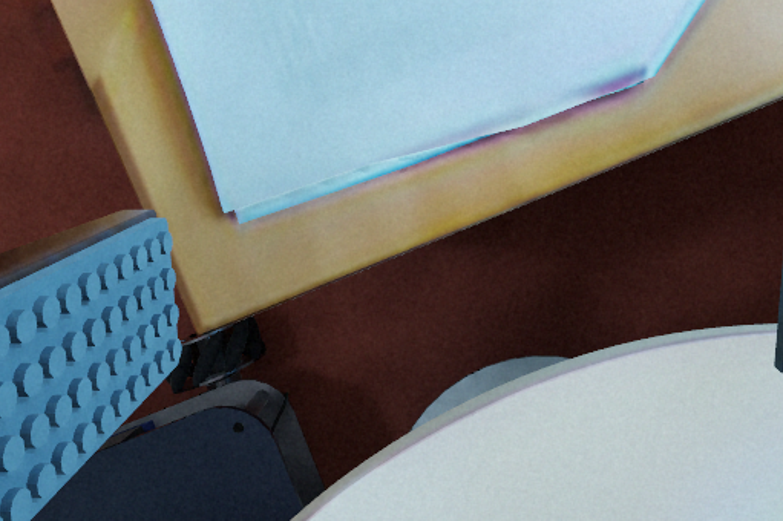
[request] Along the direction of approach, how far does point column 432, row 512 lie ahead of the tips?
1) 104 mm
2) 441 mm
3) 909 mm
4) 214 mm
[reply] 4
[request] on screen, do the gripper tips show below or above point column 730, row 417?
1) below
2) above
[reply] 2
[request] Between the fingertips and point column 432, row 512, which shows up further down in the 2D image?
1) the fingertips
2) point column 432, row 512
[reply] 2
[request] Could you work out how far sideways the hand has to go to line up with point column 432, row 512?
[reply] left 12 mm
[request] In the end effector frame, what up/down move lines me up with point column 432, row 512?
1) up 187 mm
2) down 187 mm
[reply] 2
